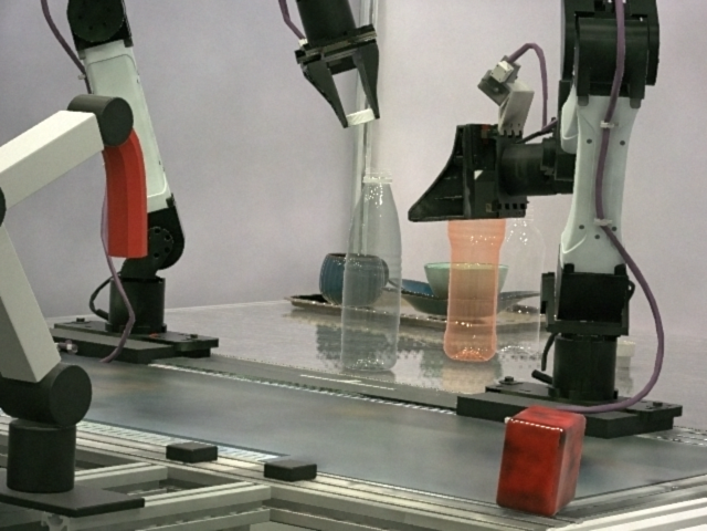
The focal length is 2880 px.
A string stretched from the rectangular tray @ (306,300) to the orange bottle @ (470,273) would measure 0.49m.
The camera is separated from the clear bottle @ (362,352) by 3.16m.
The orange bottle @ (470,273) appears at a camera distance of 3.29m.
